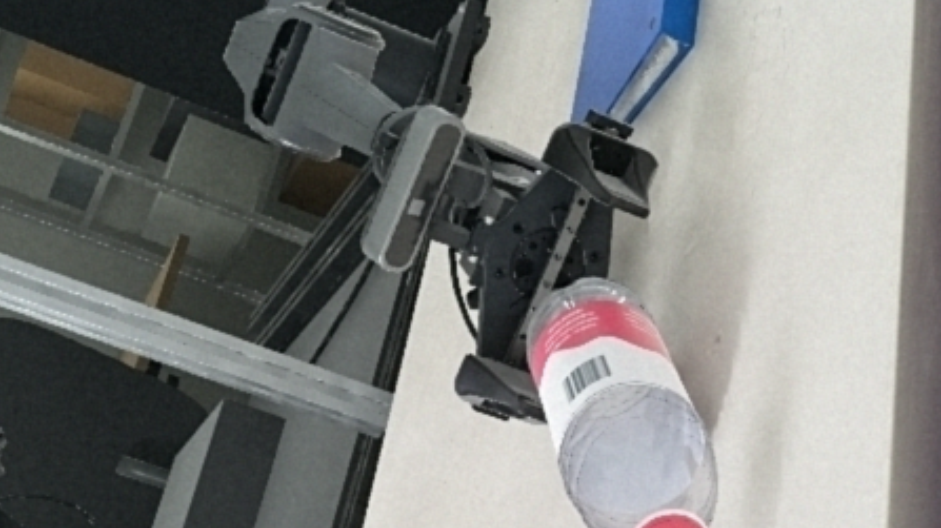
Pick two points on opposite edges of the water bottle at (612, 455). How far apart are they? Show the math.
Actual span ≈ 6.1 cm
Endpoints: (563, 479), (698, 415)
Apparent span = √((698 − 563)² + (479 − 415)²) = 149 px
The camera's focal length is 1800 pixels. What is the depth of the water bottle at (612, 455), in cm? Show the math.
Depth = focal length × actual span ÷ apparent span = 1800 × 6.1 ÷ 149 = 73.7 cm
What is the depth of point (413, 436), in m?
1.258
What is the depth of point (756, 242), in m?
0.788
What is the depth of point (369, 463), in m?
1.469
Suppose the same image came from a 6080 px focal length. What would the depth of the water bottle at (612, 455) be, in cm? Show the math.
Depth = focal length × actual span ÷ apparent span = 6080 × 6.1 ÷ 149 = 248.9 cm
